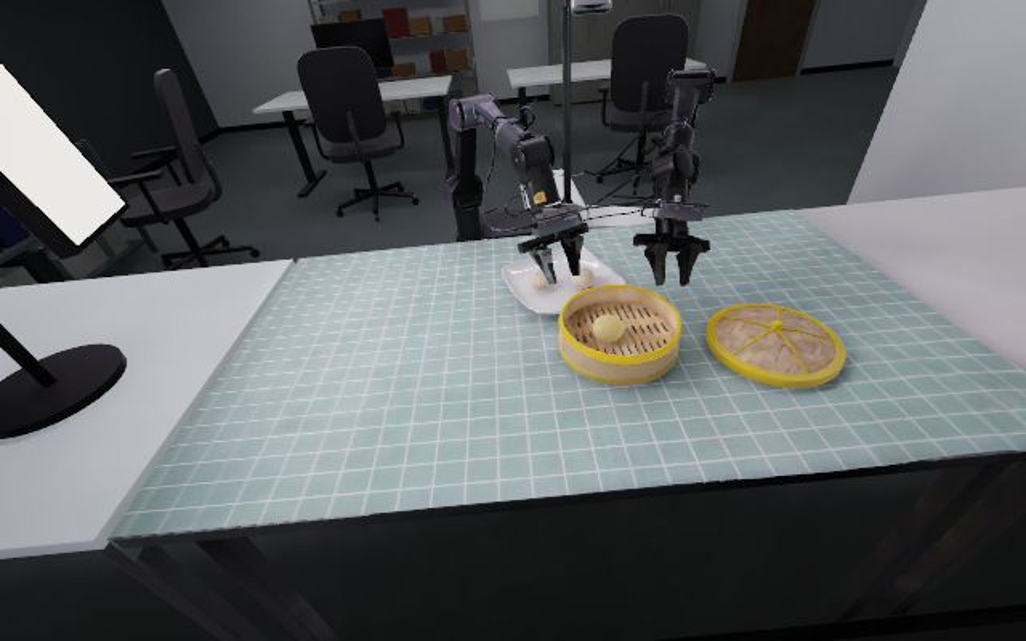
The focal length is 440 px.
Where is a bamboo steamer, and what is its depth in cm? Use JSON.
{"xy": [654, 306], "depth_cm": 86.1}
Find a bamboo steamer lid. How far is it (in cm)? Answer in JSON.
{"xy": [776, 335], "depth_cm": 76.8}
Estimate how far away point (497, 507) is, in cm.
61.1
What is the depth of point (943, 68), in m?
1.513
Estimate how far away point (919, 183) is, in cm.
164.2
